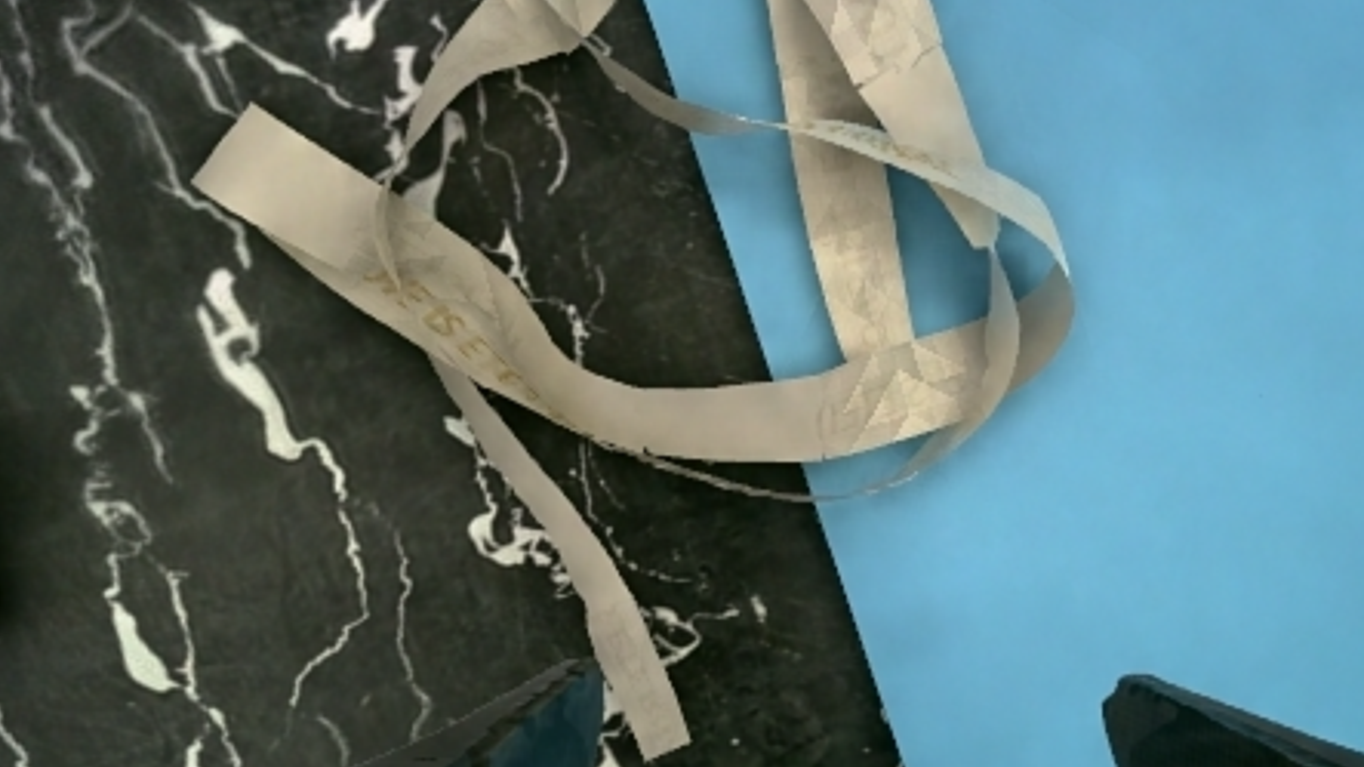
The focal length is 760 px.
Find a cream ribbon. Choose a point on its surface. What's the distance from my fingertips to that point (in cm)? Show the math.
Where the fingertips would meet: pixel (854, 656), depth ≈ 12.7 cm
Cream ribbon: pixel (481, 331), depth ≈ 20.6 cm
Ahead = object depth − fingertip depth = 20.6 − 12.7 = 7.9 cm
Right of the fingertips ≈ -9.3 cm
Down from the fingertips ≈ -6.9 cm
Total distance = √(ahead² + right² + down²) = √(7.9² + (-9.3)² + (-6.9)²) = 14.0 cm
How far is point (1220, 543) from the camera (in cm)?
22.0
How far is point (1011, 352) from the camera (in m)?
0.19
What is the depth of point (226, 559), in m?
0.21
